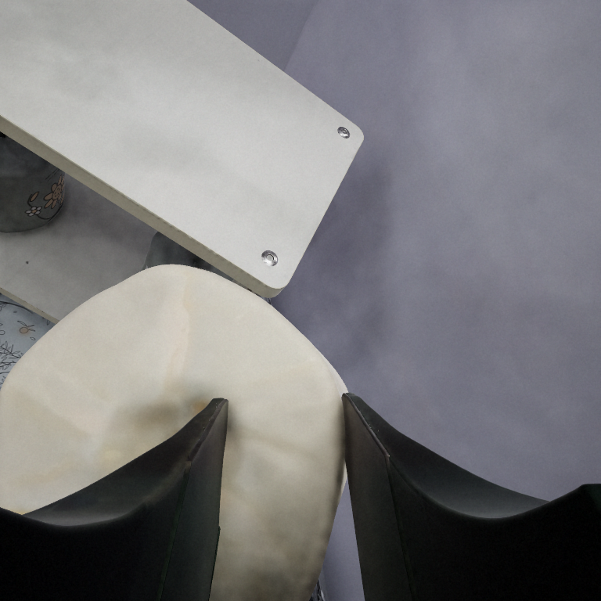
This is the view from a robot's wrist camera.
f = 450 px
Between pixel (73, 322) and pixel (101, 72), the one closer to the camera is pixel (73, 322).
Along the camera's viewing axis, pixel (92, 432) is 5 inches out.
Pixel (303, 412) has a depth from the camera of 5 inches.
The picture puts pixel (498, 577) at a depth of 2 inches.
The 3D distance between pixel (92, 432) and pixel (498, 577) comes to 5 inches.
